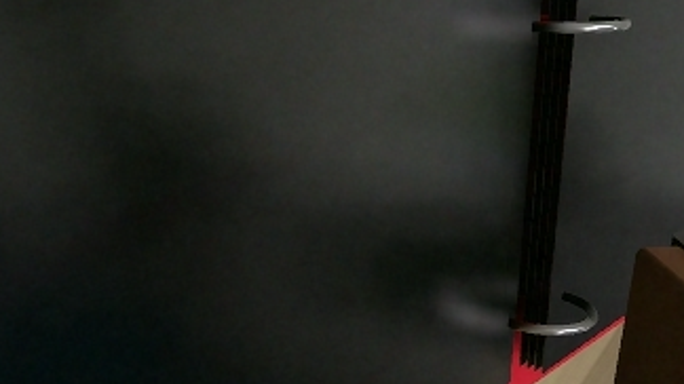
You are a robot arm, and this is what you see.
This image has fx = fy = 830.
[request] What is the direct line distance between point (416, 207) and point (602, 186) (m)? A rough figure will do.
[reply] Approximately 0.13m.
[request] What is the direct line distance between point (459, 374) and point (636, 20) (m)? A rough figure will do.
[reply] Approximately 0.13m.
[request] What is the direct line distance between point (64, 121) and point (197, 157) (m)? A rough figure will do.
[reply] Approximately 0.02m.
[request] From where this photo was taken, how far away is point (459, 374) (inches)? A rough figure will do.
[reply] Approximately 8in.
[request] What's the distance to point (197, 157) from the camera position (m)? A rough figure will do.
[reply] Approximately 0.08m.
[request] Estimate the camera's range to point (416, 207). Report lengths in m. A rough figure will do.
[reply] Approximately 0.15m.
